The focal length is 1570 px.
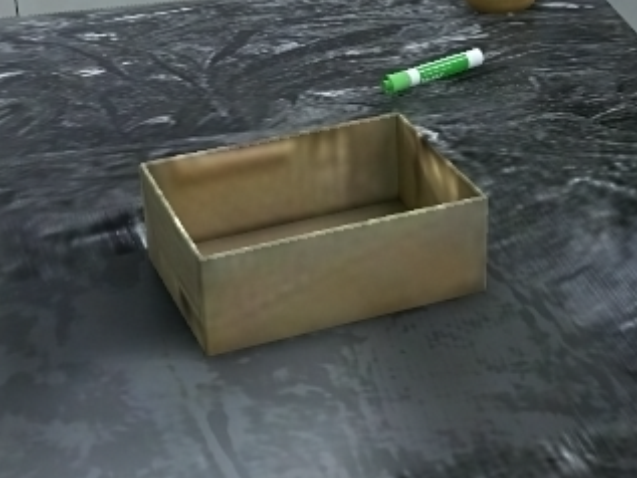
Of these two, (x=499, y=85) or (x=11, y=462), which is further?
(x=499, y=85)

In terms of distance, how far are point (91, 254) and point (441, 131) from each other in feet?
1.219

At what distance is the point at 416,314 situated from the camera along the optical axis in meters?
1.201

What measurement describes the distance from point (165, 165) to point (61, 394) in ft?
0.740

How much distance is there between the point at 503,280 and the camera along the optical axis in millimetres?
1241

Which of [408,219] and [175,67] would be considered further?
[175,67]

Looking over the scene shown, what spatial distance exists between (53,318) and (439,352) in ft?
0.989

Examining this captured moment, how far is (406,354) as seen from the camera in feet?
3.785

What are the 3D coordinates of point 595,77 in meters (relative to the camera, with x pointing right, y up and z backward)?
(0.277, 0.162, -1.576)

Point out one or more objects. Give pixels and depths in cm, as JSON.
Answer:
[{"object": "green marker", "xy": [418, 75], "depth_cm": 156.4}, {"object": "brown box", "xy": [306, 240], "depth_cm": 114.4}]

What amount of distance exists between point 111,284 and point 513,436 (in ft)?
1.208

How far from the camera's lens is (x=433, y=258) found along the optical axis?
1.194 m

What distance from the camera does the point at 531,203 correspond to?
135.0 cm

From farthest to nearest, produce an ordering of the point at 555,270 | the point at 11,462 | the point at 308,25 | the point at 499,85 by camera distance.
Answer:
1. the point at 308,25
2. the point at 499,85
3. the point at 555,270
4. the point at 11,462

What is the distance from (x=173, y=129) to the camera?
4.941 feet

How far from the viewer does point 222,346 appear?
1.159 m

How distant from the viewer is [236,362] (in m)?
1.152

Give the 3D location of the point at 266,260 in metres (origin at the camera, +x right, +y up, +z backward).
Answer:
(-0.038, -0.015, -1.139)
